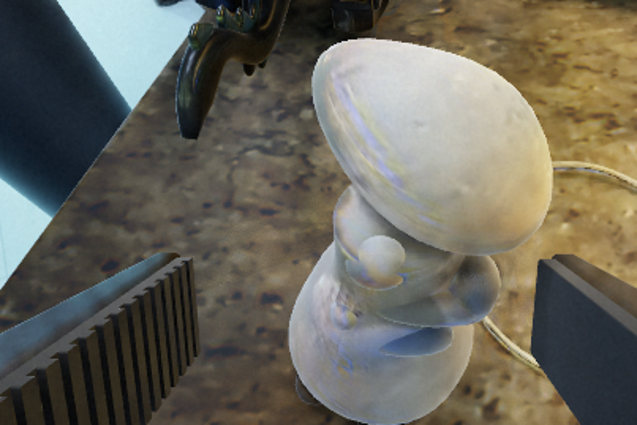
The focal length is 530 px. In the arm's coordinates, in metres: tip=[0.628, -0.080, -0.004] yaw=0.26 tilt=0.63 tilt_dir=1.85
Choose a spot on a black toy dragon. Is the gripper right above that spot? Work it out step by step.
Black toy dragon: pixel (196, 76)
Spot straight below the gripper: (365, 298)
Error right in the picture: about -0.058 m
Error up in the picture: about 0.086 m
Picture right, in the arm's axes = (cos(yaw), sin(yaw)) = (cos(0.26), sin(0.26)) = (0.966, 0.257)
Picture up, in the arm's axes = (-sin(yaw), cos(yaw)) = (-0.257, 0.966)
Move = error right * picture right + error up * picture up = -0.058 * (0.966, 0.257) + 0.086 * (-0.257, 0.966) = (-0.078, 0.068) m
Goal = tip + move = (0.628, -0.080) + (-0.078, 0.068) = (0.550, -0.012) m
Distance to move = sqrt((-0.078)^2 + 0.068^2) = 0.103 m
Lined up (within 0.02 m)? 0.103 >= 0.02, so no
